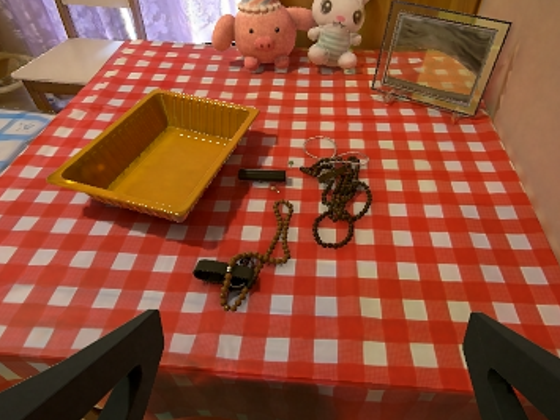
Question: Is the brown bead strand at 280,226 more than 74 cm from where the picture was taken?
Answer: No.

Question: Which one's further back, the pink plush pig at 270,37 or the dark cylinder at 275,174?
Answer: The pink plush pig.

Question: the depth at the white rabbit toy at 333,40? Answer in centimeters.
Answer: Approx. 77.6 cm.

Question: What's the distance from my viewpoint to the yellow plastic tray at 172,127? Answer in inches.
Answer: Approx. 27.4 in.

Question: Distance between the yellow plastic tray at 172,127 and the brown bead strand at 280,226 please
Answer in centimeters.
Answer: Approx. 31.3 cm.

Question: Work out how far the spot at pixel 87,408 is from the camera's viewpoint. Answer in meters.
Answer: Approx. 0.080 m.

